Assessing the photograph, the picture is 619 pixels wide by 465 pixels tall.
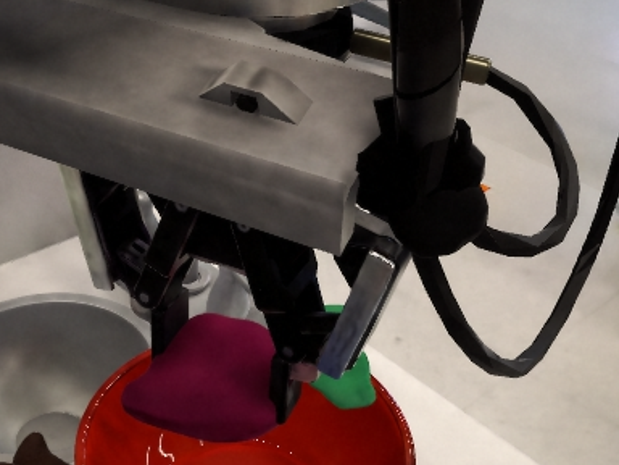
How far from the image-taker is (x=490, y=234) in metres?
0.175

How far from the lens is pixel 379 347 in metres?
1.222

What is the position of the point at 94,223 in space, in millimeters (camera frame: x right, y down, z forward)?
(-85, -4, 316)

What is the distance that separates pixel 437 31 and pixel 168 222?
18.2 centimetres

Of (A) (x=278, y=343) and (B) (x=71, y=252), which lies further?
(B) (x=71, y=252)

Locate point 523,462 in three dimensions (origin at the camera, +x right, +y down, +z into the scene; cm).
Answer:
(12.6, 13.6, 48.6)

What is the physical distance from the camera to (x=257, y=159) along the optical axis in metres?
0.166

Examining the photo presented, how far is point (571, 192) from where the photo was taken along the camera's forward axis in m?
0.206

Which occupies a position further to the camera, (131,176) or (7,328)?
(7,328)

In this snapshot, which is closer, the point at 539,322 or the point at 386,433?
the point at 386,433

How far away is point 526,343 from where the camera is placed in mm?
1262

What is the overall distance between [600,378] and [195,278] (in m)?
0.828

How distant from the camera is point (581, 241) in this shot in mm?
1520

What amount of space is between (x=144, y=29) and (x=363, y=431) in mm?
279

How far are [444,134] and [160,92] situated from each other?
66 millimetres

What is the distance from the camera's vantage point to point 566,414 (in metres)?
1.140

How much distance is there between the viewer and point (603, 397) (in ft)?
3.853
